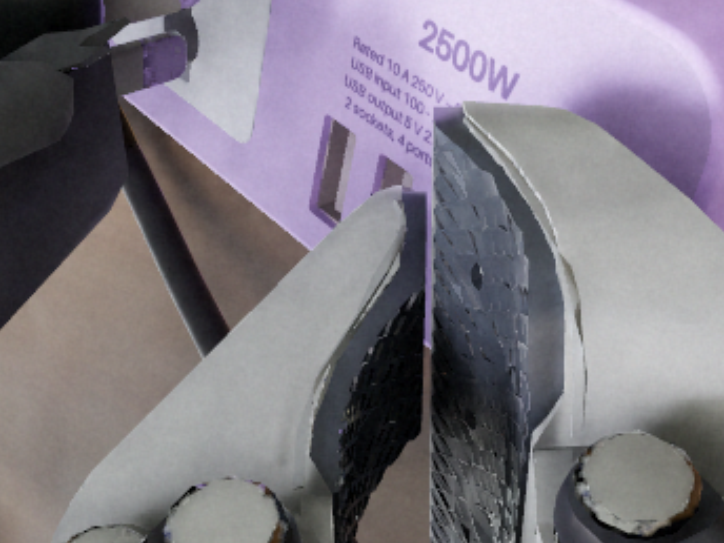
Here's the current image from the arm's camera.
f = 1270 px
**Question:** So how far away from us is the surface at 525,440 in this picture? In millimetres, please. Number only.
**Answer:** 89

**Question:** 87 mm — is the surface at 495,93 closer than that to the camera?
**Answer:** Nope.

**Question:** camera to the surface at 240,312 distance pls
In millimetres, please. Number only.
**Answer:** 233

